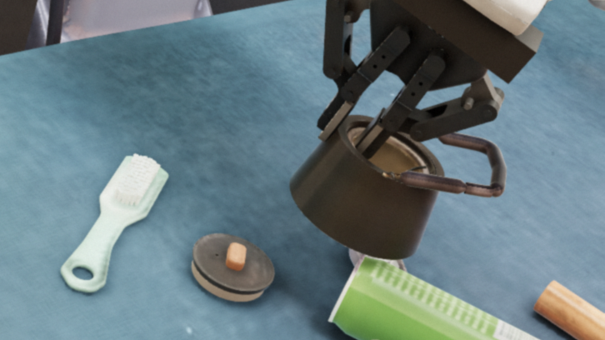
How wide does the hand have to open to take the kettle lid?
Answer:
~0.06 meters
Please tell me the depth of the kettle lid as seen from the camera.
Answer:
~0.90 meters
